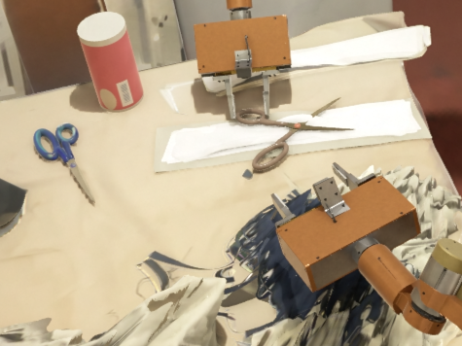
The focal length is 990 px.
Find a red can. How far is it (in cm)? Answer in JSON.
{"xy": [111, 71], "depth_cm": 167.1}
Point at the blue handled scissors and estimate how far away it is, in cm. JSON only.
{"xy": [64, 152], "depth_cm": 164.6}
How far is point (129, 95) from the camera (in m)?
1.717
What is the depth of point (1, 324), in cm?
140.5
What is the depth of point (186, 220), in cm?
152.4
